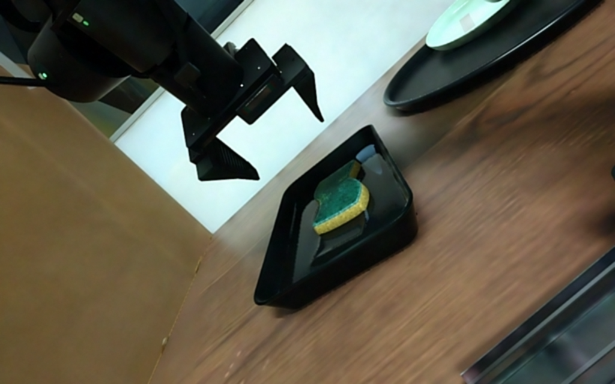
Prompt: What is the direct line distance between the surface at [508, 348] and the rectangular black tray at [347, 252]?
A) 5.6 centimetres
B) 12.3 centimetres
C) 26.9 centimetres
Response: B

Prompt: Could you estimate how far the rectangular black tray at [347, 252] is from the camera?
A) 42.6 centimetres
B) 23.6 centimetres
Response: B

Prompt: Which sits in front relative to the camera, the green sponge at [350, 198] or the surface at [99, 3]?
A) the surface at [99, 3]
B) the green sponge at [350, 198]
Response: A

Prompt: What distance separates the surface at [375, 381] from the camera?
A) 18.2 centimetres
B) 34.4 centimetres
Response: A

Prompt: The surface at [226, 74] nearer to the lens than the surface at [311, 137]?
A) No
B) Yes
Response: B

